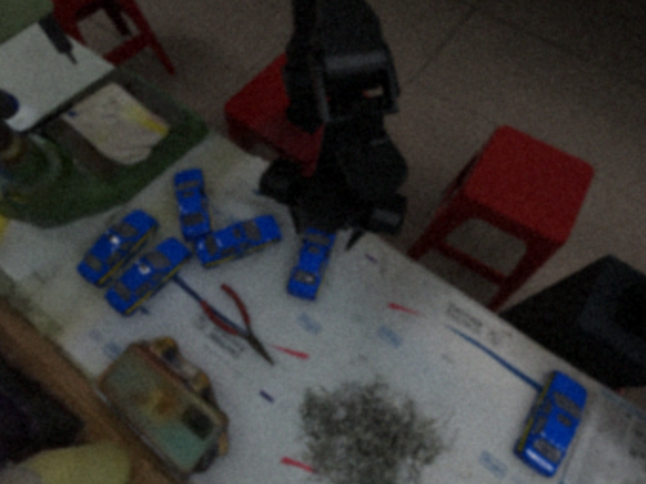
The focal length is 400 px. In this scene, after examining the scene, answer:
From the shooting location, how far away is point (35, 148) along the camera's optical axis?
56.8 cm

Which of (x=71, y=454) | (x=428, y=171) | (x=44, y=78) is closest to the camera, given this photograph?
(x=71, y=454)

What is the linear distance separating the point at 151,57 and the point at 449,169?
1.395 metres

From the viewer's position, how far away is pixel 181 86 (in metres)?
1.691

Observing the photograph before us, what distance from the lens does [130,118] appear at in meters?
0.652

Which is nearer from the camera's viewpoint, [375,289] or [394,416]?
[394,416]

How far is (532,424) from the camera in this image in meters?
0.518

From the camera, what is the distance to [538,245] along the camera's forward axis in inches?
38.47

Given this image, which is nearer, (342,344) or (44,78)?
(342,344)

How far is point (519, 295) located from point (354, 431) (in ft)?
3.451

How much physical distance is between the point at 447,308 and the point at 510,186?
0.542m

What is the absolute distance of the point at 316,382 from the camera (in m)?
0.550

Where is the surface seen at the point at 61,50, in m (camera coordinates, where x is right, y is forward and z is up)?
(-0.364, 0.542, 0.268)

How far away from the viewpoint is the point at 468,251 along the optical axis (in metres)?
1.416

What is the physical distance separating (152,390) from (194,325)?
10.6cm

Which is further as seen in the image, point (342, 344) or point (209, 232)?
point (209, 232)

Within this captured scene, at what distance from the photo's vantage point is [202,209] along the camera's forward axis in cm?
61.4

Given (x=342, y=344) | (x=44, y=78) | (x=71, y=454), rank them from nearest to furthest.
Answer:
(x=71, y=454), (x=342, y=344), (x=44, y=78)

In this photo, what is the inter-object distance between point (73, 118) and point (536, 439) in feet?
2.720

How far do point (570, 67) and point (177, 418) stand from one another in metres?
2.098

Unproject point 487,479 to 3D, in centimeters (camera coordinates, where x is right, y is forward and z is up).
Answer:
(20.7, 51.1, -29.9)

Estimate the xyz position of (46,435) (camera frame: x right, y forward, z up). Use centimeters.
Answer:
(-27.3, 39.5, -19.0)

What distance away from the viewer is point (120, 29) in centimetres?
176.5
